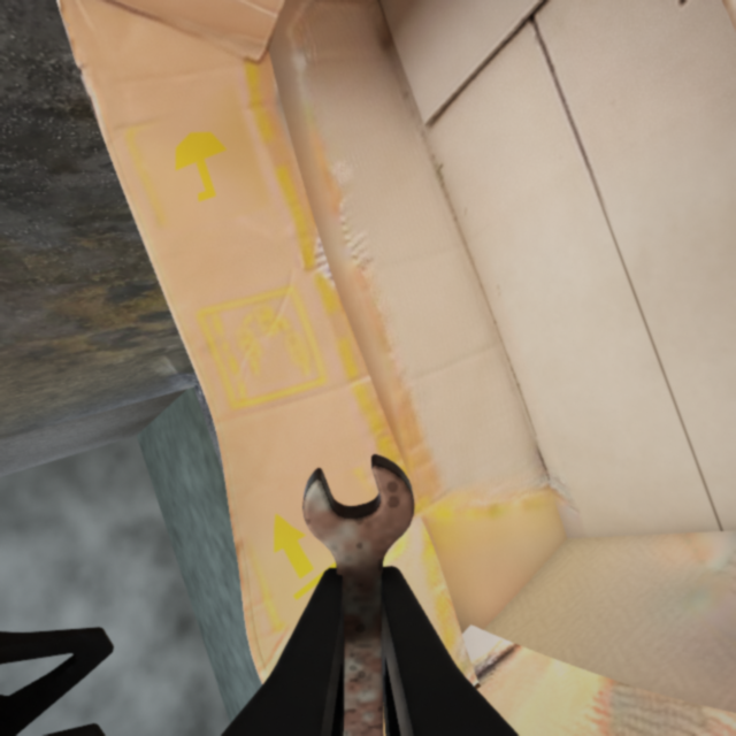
Question: Range to the point at (298, 202)? I need it in centimeters.
Answer: 44.3

Question: Do you think the point at (704, 1) or the point at (667, 504) is closer to the camera?
Answer: point at (704, 1)

Question: What distance separates the point at (298, 202) from the point at (350, 196)? I need it in centimeters.
Answer: 5.8

